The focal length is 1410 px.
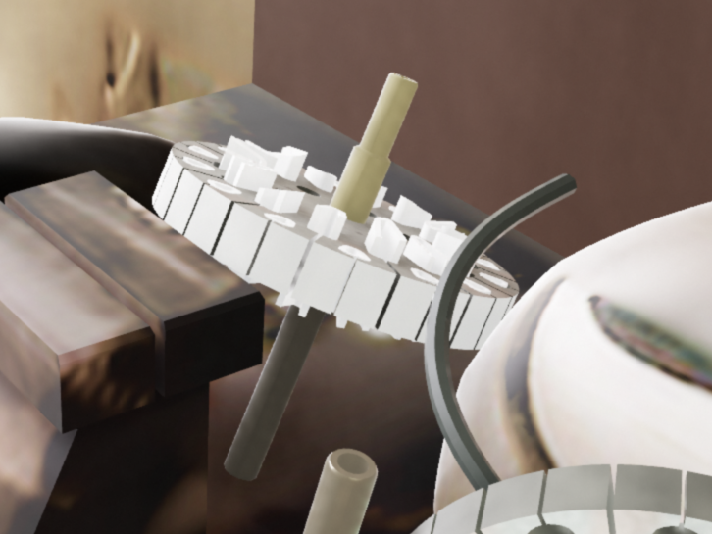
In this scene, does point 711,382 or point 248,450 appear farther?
point 248,450

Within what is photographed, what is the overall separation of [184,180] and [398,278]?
75 mm

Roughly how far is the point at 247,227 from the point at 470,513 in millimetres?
137

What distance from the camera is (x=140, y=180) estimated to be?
0.520 metres

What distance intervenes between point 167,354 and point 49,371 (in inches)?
1.30

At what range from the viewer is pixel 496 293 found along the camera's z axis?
1.473 feet

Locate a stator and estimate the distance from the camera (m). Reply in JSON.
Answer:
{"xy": [355, 257], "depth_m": 0.417}

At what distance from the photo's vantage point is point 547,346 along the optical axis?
0.371 meters

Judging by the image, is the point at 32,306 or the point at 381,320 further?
the point at 381,320

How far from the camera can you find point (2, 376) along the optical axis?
420 millimetres

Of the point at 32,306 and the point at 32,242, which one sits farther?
the point at 32,242

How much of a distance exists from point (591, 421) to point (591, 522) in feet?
0.183

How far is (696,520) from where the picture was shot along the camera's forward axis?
29.1 cm

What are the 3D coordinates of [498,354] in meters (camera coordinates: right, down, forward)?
(0.039, 0.024, 0.393)

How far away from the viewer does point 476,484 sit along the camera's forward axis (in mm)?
335

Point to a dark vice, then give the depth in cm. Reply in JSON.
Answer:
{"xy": [80, 440], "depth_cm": 39.5}

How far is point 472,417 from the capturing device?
387 mm

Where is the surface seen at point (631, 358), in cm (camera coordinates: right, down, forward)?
(6.7, 2.2, 34.7)

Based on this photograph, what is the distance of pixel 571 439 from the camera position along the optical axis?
1.162 feet
